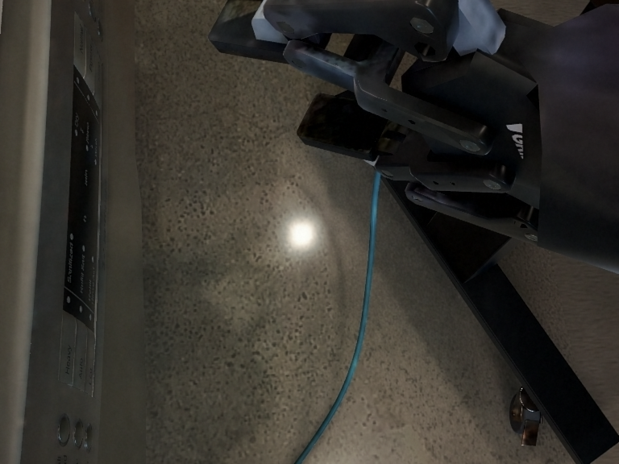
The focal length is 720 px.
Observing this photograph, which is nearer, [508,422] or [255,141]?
[508,422]

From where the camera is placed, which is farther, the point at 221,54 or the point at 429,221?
the point at 221,54

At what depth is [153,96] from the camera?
1.229 metres

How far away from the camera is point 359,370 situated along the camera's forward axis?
3.604 feet

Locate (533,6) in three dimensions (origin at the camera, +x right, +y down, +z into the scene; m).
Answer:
(0.442, -0.445, 1.416)

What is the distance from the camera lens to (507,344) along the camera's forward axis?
1029mm

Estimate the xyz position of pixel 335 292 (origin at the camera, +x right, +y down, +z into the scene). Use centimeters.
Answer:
(4.2, 9.7, 114.0)

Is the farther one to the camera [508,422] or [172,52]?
[172,52]

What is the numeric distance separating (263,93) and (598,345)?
70.5cm

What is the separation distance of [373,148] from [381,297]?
0.887 m

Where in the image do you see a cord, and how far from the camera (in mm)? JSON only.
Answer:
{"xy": [326, 420], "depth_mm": 1030}

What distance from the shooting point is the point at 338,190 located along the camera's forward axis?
1208mm

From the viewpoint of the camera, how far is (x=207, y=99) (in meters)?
1.240

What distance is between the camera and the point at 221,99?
124.4 centimetres

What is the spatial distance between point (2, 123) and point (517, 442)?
98.1cm

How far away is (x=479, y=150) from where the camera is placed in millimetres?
206

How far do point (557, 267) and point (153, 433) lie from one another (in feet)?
2.315

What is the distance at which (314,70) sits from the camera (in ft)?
0.715
